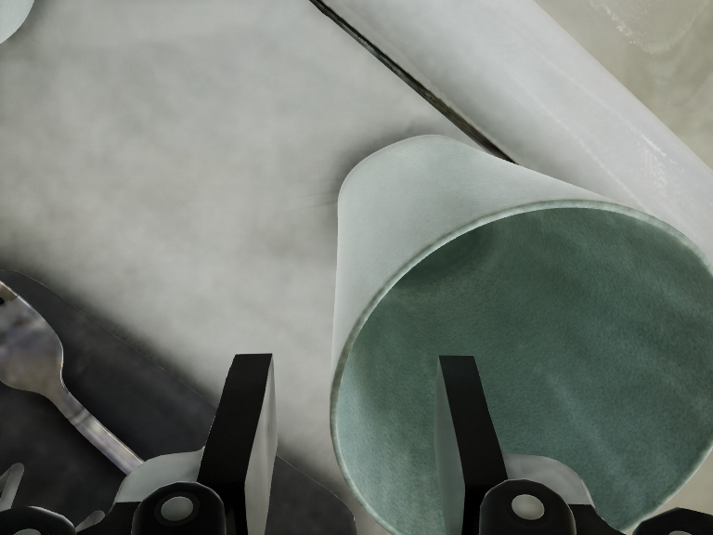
Q: In this picture, how far from the camera is pixel column 689, row 385? Tell me briefly.
A: Roughly 17.1 cm from the viewpoint.
Q: What distance separates pixel column 510, row 410 from the camera? Tell me briefly.
A: Maybe 21.1 cm.
Q: the depth at pixel column 446, row 234? Tell me briefly.
A: Roughly 13.5 cm from the viewpoint.
Q: Distance of pixel column 178, row 101 from the lens? Answer in a sentence.
A: The depth is 24.4 cm.
